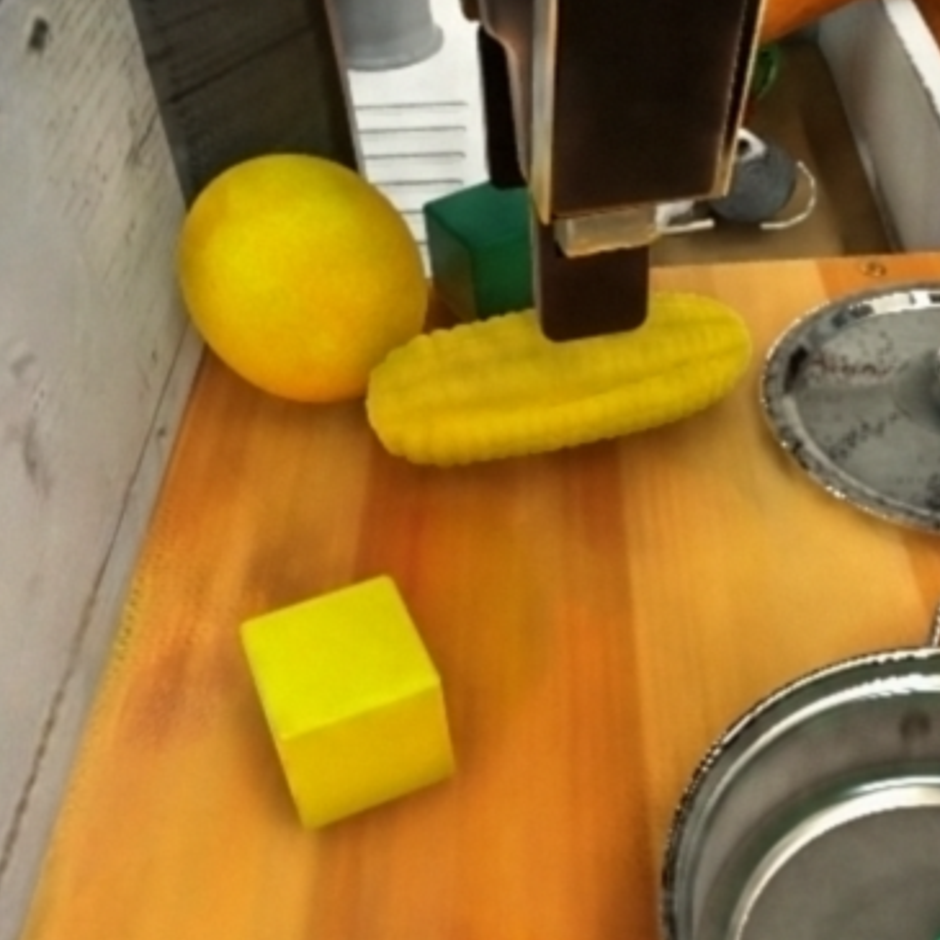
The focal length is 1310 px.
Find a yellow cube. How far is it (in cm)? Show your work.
Location: (341, 683)
Edge pixels: (319, 597), (387, 800)
Size in the image = √((387 − 319)² + (800 − 597)²) = 214 px
Actual size ≈ 3.9 cm
Distance from the camera = focal length × actual size / size in the image = 1310 × 3.9 / 214 = 23.9 cm
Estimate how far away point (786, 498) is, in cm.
29.8
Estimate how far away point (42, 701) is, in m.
0.242
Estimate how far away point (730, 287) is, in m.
0.363
